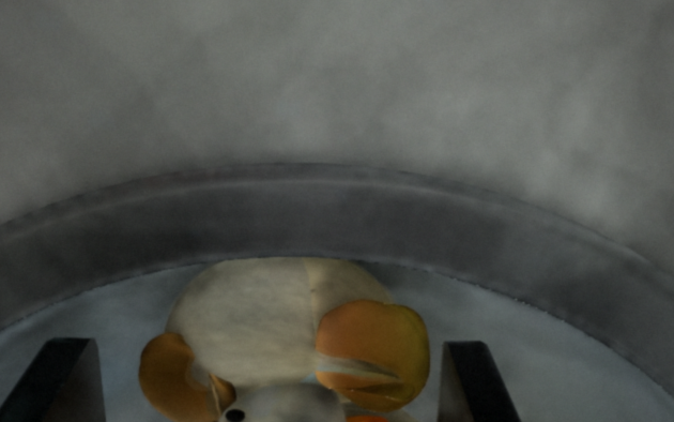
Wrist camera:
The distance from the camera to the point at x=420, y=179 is 8.6 centimeters.
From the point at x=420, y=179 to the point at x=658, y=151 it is 2.7 centimeters.
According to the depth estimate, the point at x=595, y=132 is 8.6 centimeters from the camera.
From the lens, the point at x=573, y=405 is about 14.0 centimeters away.
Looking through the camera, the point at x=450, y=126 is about 8.5 centimeters away.
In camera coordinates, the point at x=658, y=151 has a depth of 8.7 centimeters.
